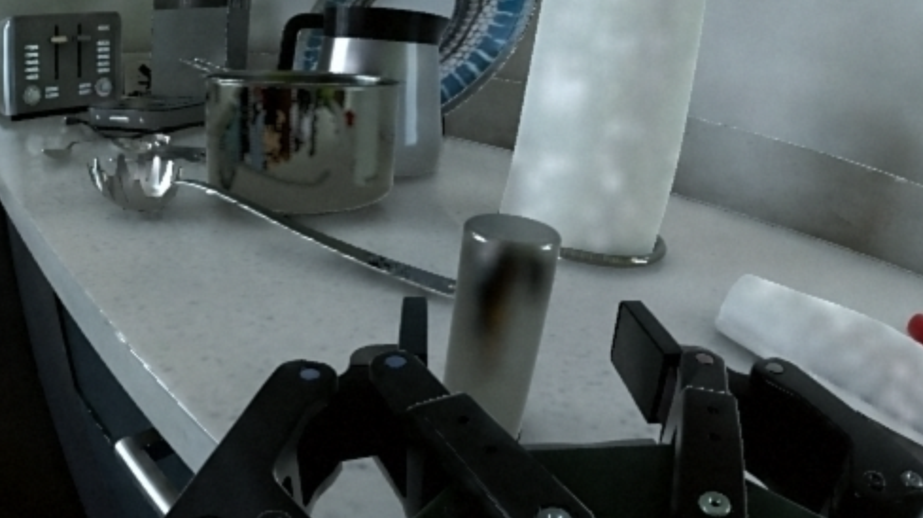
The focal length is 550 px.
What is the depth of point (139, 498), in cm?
38.7
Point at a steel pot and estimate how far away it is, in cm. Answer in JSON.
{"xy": [309, 163], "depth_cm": 38.3}
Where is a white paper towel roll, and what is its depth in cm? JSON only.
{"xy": [628, 142], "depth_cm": 34.7}
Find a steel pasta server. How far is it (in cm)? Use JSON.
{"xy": [148, 193], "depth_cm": 41.6}
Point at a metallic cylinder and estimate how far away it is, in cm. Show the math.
Pixel: (487, 320)
Edges: (452, 315), (542, 333)
Apparent size = √((542 − 452)² + (333 − 315)²) = 92 px
Physical size ≈ 3.0 cm
Distance = focal length × physical size / apparent size = 550 × 3.0 / 92 = 17.9 cm
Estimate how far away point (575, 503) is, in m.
0.07
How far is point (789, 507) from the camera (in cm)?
7.2
